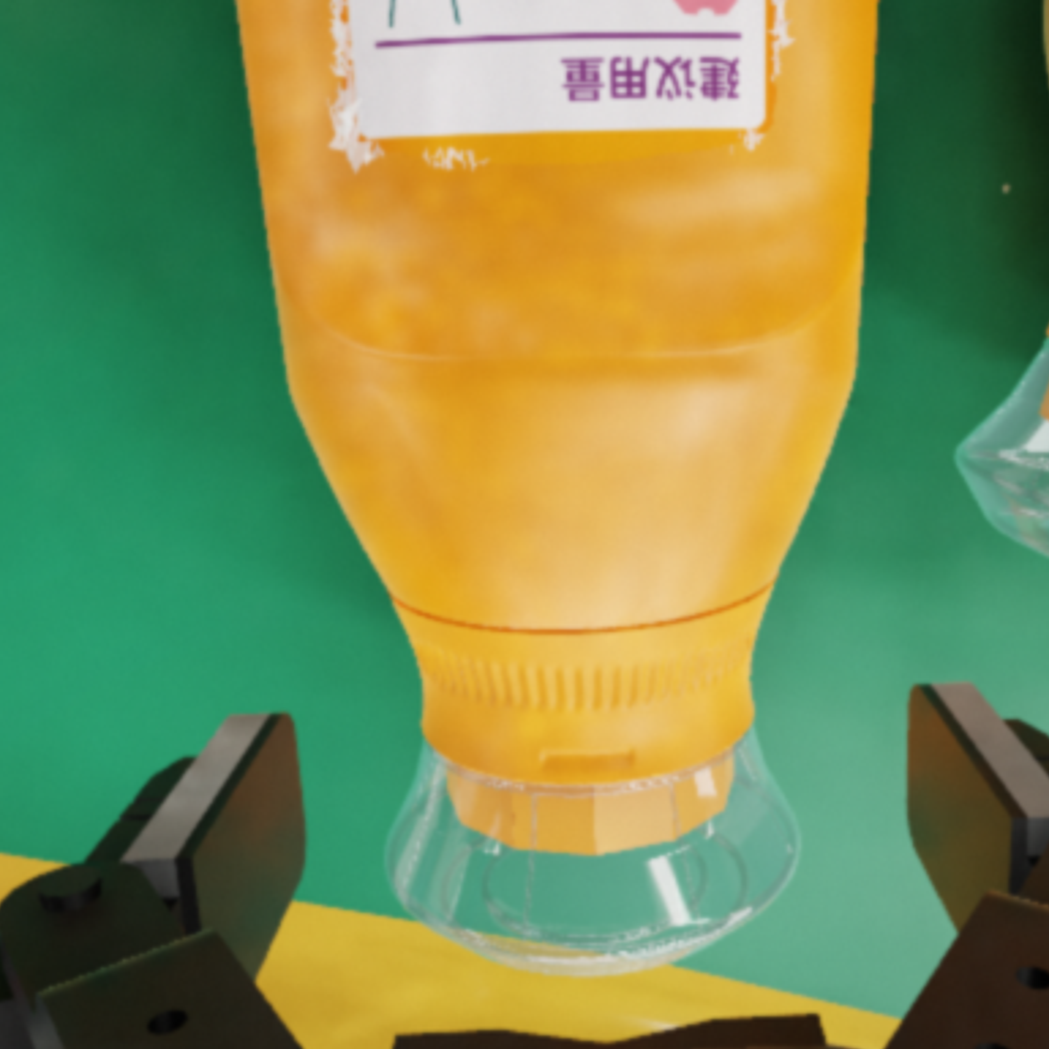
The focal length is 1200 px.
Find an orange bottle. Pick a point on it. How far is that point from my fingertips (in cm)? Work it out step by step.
Where the fingertips would meet: at (605, 759), depth ≈ 15.3 cm
Orange bottle: at (638, 53), depth ≈ 13.5 cm
Forward = object depth - fingertip depth = 13.5 - 15.3 = -1.8 cm
Right of the fingertips ≈ 0.4 cm
Down from the fingertips ≈ -8.4 cm
Distance = √(forward² + right² + down²) = √((-1.8)² + 0.4² + (-8.4)²) = 8.6 cm
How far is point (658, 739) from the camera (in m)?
0.159
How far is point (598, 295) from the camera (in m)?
0.136
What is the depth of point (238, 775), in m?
0.128
